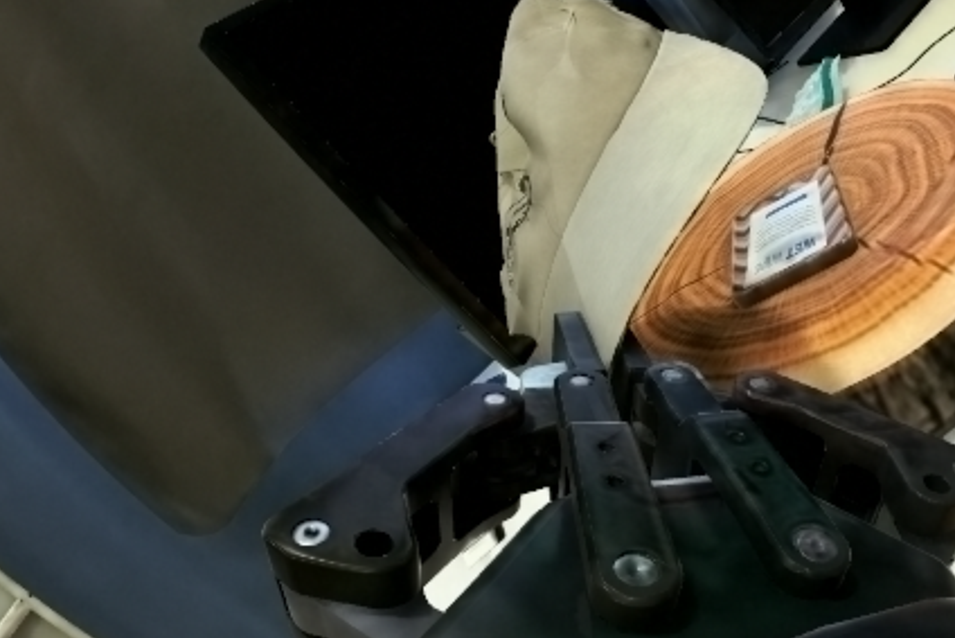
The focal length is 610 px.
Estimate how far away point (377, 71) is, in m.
0.444
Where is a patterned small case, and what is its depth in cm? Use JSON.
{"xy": [816, 262], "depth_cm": 30.5}
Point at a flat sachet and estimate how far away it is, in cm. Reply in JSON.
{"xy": [780, 244], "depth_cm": 33.4}
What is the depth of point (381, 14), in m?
0.467
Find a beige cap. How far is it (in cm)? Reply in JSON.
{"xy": [634, 174], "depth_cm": 16.6}
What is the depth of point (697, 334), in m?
0.358
